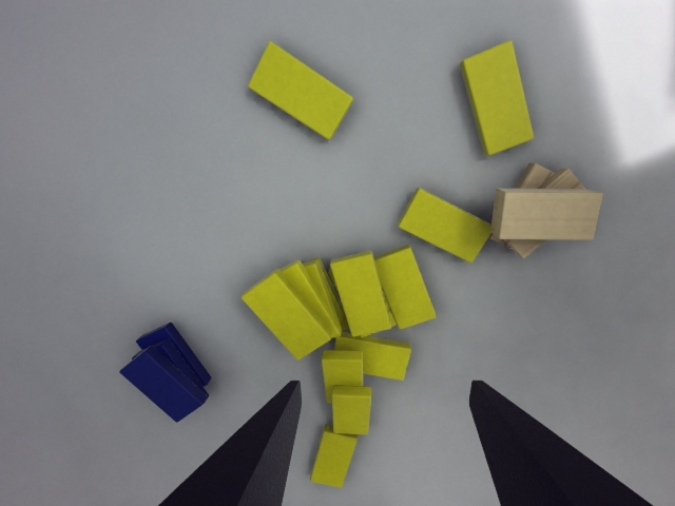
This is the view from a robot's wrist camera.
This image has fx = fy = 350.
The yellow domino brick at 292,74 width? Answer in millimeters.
Around 21 millimeters
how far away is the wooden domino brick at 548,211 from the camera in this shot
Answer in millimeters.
Around 146 millimeters
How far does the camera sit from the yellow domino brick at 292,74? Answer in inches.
Around 6.0 inches
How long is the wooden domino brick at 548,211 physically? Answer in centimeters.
Around 4.0 centimeters
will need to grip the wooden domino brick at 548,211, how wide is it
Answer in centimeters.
Around 2.1 centimeters
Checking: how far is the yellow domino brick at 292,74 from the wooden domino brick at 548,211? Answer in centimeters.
Around 12.3 centimeters
